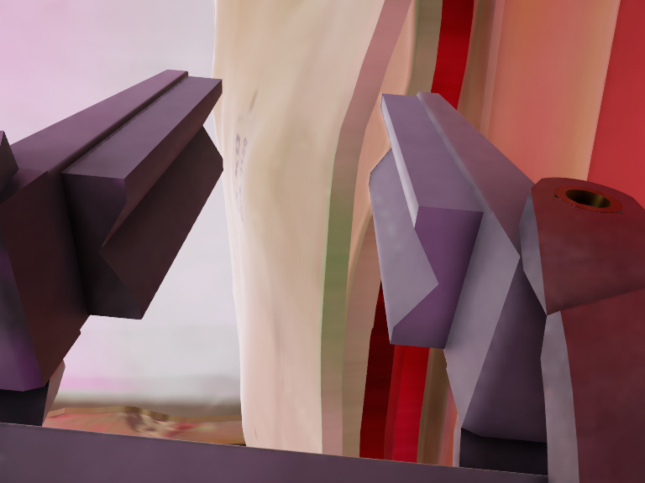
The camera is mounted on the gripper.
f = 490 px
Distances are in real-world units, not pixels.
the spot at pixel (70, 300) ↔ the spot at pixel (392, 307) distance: 4.3 cm
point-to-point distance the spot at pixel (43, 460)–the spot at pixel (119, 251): 4.5 cm
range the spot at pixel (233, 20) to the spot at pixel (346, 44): 13.2 cm
